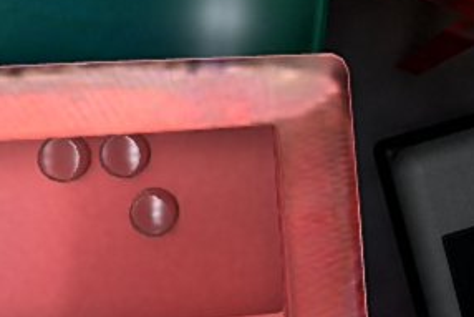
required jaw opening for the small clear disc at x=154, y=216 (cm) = 1.4
